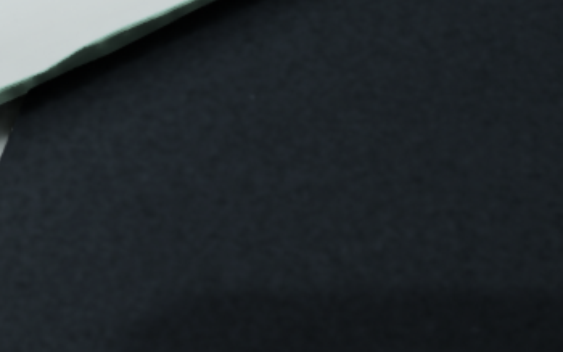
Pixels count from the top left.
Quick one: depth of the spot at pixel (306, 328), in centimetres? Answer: 11.8
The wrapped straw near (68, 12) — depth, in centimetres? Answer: 12.3
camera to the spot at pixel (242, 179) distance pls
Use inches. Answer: 4.9
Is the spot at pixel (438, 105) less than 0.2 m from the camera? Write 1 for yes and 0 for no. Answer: 1
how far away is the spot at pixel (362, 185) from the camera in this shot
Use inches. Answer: 4.9
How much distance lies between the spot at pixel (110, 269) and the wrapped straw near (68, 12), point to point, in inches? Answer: 1.1
